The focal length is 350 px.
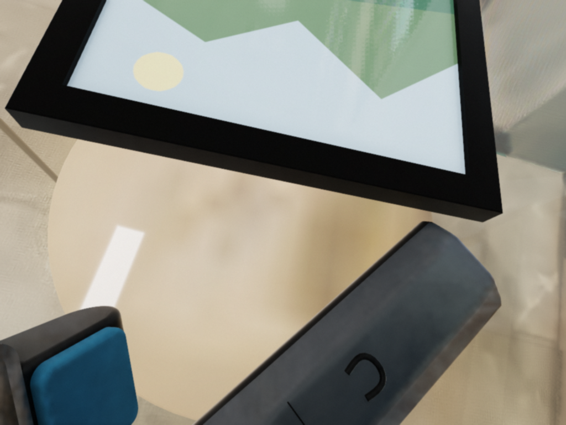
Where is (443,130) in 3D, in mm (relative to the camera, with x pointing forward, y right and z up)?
(165, 76, 39)

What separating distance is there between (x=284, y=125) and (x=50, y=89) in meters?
0.092

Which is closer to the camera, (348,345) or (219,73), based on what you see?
(348,345)

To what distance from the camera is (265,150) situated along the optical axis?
0.461 feet

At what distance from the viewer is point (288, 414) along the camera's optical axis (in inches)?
4.12

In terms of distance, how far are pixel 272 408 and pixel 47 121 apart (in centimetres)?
13.0

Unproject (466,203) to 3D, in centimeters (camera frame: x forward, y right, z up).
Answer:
(14.9, 7.9, 0.4)

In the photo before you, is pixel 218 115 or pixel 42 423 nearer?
pixel 42 423

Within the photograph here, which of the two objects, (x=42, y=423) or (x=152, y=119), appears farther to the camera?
(x=152, y=119)

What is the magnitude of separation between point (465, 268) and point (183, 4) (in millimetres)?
170

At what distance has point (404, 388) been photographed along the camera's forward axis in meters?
0.115

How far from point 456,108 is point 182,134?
0.132 metres

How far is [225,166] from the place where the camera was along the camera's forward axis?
14.6cm

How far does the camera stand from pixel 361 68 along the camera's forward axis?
0.169m

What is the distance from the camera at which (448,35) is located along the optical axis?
190 mm

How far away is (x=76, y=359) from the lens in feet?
0.204

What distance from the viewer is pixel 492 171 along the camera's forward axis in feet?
0.518
